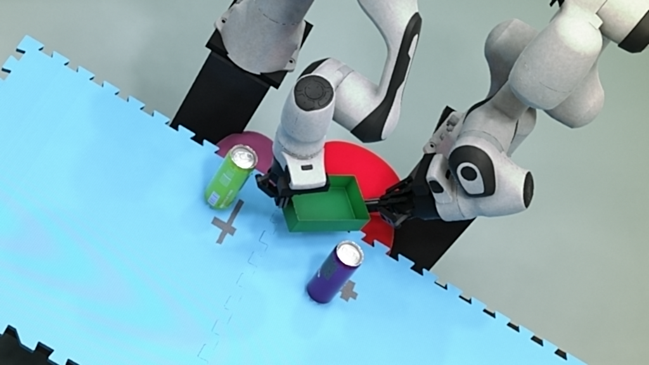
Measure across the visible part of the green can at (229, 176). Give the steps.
Real size ~ 5.8 cm
Opposite edges: (218, 169), (243, 185)
Size in the image = sqrt((243 - 218)**2 + (185 - 169)**2) = 30 px
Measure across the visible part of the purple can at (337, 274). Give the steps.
Real size ~ 5.8 cm
Opposite edges: (322, 262), (346, 281)
Size in the image = sqrt((346 - 322)**2 + (281 - 262)**2) = 31 px
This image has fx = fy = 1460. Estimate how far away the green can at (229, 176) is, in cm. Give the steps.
Distance = focal length * real size / size in the image = 1460 * 5.8 / 30 = 282.3 cm
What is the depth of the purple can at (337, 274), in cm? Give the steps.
Distance = focal length * real size / size in the image = 1460 * 5.8 / 31 = 273.2 cm
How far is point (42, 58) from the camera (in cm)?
284.5
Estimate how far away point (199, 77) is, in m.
2.986
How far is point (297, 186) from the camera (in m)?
2.562
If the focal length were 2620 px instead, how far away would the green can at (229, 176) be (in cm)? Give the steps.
Distance = focal length * real size / size in the image = 2620 * 5.8 / 30 = 506.5 cm
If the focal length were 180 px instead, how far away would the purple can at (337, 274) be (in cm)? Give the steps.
Distance = focal length * real size / size in the image = 180 * 5.8 / 31 = 33.7 cm
